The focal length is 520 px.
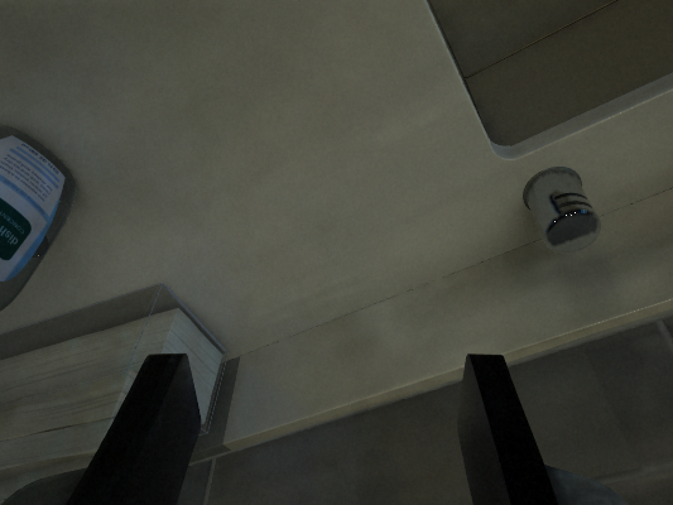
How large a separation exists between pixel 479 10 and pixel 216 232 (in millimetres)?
316

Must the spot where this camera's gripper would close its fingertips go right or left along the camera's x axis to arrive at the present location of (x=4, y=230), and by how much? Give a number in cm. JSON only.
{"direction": "left", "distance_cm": 21.1}

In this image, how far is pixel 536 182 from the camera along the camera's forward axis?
0.399 metres

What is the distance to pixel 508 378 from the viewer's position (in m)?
0.093

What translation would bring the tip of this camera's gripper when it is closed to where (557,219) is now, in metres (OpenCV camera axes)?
(0.159, -0.050, 0.250)

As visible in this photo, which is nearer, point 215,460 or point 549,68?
point 549,68

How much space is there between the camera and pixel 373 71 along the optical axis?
1.147ft

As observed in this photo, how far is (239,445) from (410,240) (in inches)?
9.82

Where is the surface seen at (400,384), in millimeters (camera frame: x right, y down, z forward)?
(53, 108, 421)

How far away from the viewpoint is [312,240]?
1.480ft

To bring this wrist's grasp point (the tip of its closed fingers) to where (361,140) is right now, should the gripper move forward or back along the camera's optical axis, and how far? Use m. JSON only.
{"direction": "forward", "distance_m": 0.274}

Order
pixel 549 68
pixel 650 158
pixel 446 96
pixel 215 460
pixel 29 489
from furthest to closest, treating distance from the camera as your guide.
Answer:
pixel 215 460 → pixel 549 68 → pixel 650 158 → pixel 446 96 → pixel 29 489

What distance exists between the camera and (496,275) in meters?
0.442

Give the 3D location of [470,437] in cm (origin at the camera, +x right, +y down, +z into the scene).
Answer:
(2.5, 3.5, 9.6)

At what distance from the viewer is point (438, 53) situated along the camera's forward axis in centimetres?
34.0

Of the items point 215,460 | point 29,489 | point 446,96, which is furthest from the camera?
point 215,460

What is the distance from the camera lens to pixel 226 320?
0.524 m

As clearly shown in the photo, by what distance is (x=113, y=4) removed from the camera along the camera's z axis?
0.327 m

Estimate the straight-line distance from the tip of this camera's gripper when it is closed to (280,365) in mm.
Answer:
418

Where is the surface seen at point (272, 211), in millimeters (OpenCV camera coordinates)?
(-53, -34, 431)

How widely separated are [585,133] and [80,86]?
0.362 metres

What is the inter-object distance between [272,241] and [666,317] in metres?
0.308

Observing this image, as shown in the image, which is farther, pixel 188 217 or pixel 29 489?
pixel 188 217

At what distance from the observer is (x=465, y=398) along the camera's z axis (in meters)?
0.101

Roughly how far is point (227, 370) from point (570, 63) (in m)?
0.445

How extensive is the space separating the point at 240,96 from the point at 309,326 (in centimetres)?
24.9

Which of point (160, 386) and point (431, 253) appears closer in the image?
point (160, 386)
